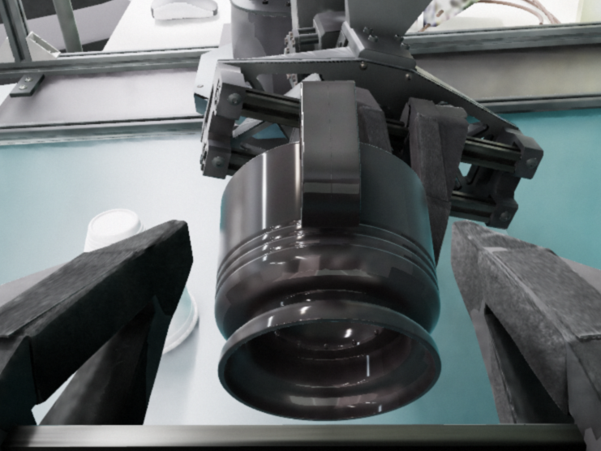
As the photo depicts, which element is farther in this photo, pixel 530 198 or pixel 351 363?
pixel 530 198

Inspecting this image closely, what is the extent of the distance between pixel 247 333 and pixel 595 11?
814mm

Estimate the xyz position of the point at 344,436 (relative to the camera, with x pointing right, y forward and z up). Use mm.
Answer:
(5, 85, -25)

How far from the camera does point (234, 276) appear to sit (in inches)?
8.36

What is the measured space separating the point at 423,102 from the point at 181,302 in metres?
0.213

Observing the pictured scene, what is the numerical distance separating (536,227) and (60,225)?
14.69 inches

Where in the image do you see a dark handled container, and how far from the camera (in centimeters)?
(319, 233), 20.6 centimeters

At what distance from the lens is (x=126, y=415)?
12.7 centimetres

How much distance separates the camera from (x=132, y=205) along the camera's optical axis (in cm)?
58.6

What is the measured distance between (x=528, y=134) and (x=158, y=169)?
1.116ft

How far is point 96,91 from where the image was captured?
31.02 inches

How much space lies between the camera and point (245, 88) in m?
0.289

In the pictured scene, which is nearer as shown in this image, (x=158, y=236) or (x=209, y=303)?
(x=158, y=236)

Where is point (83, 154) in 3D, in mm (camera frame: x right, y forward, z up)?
(-204, 664, 67)

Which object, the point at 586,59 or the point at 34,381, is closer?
the point at 34,381

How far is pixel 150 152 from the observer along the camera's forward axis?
66.1cm

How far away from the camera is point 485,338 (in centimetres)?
13.8

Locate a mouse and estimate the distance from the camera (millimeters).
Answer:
(163,5), 994 millimeters

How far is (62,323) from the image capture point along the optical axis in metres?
0.100
